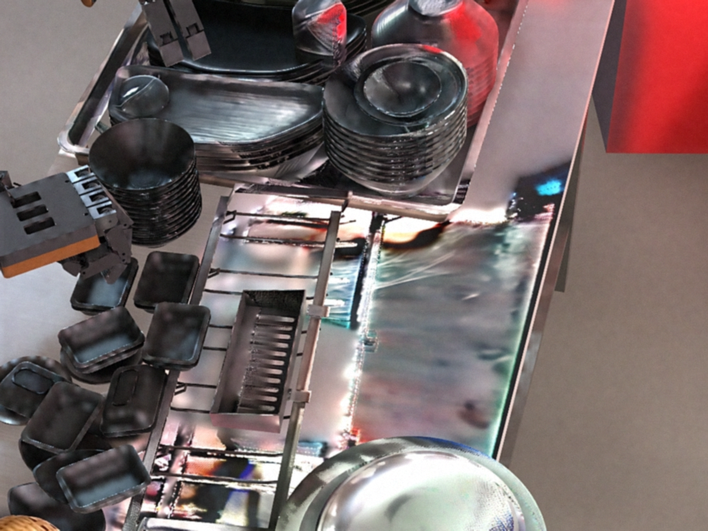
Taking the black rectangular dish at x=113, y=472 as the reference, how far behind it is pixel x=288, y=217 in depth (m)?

0.35

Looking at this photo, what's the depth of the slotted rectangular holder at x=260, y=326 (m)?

1.94

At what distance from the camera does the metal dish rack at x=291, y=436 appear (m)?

1.79

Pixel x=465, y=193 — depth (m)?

2.06

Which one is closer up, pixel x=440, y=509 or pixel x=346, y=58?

pixel x=440, y=509

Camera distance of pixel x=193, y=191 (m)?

1.99

